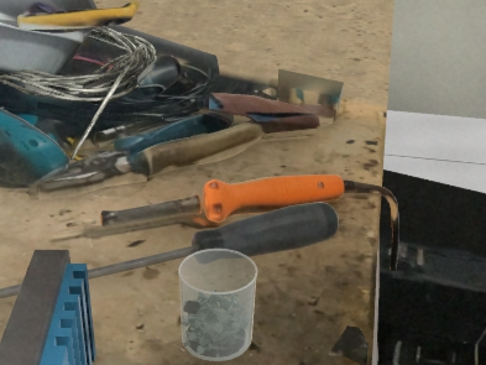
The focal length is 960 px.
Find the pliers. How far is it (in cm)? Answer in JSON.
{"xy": [144, 149], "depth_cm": 78.9}
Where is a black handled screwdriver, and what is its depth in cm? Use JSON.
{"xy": [289, 234], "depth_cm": 66.2}
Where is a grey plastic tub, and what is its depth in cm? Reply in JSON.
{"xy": [51, 20], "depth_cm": 78.7}
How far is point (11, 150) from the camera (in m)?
0.740
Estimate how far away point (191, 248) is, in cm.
65.3
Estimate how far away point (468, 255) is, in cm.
170.1
